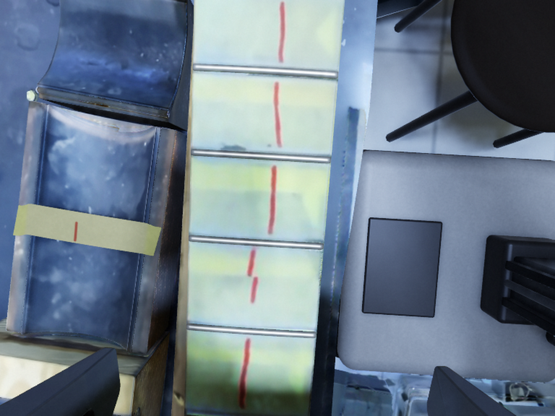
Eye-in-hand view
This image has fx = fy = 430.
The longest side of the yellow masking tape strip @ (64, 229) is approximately 7 centimeters.
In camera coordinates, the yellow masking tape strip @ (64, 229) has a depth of 20 centimeters.
